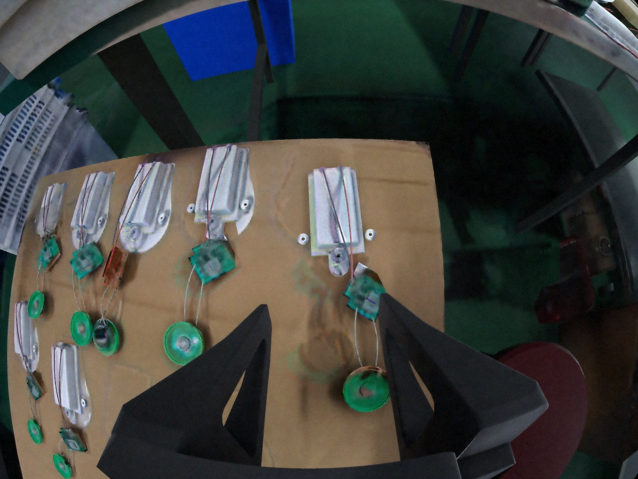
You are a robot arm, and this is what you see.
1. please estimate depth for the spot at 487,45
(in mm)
about 1156mm
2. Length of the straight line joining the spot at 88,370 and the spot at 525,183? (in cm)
about 127.2cm
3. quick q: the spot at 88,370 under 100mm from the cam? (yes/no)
no
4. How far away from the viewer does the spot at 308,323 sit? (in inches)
about 6.4in
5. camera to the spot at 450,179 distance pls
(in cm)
about 86.2cm
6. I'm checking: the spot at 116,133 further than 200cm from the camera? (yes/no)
no
